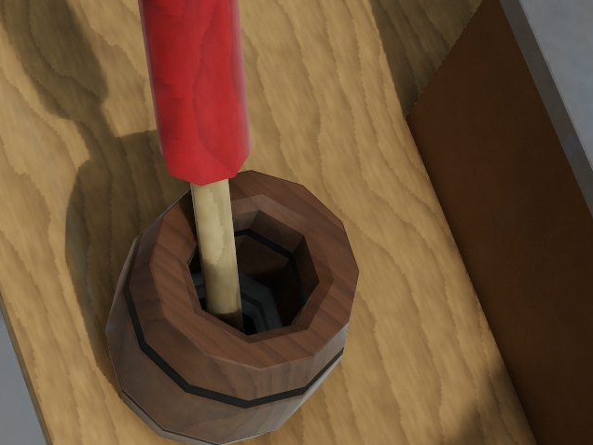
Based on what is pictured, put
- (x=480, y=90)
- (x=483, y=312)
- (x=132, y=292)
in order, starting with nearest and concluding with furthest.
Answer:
(x=132, y=292) → (x=480, y=90) → (x=483, y=312)

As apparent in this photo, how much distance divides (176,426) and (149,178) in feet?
0.200

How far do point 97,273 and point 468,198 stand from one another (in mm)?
77

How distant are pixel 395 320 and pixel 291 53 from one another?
63mm

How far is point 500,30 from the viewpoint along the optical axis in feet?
1.137

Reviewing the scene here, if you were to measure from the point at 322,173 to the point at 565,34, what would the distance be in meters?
0.072

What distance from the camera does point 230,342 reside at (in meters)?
0.314

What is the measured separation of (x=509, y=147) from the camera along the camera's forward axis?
0.355m

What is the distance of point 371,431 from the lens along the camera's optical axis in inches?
14.54

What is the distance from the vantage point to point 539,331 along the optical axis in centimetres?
36.2

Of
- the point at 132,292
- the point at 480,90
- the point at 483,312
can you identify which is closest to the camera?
the point at 132,292

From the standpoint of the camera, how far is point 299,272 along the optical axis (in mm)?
333

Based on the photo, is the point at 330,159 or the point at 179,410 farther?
the point at 330,159

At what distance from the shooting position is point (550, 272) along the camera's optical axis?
1.153ft

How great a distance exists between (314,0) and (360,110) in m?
0.027

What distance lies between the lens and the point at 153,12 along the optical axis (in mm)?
268

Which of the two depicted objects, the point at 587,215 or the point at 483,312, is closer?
the point at 587,215

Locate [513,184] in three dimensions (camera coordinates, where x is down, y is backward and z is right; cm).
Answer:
(-0.7, -35.7, 4.2)

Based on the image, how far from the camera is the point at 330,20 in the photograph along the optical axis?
40.3 cm

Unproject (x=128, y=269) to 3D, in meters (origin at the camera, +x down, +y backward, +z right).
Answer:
(0.008, -0.330, -0.030)

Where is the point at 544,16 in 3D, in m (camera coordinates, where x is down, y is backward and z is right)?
(-0.037, -0.336, 0.045)

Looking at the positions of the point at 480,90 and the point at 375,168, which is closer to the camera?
the point at 480,90

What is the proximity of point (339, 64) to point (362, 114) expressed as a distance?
0.012 m
